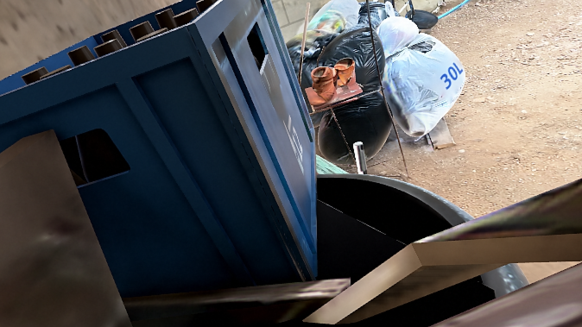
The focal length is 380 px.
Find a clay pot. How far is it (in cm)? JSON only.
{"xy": [343, 67], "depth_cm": 177.5}
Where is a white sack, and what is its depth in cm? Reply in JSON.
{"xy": [430, 90], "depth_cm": 204.1}
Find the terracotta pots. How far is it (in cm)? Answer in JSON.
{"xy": [325, 72], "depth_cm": 165.2}
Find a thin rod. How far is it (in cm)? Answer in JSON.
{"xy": [360, 158], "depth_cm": 95.4}
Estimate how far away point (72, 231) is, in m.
0.22
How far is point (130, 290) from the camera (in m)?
0.37
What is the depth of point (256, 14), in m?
0.45
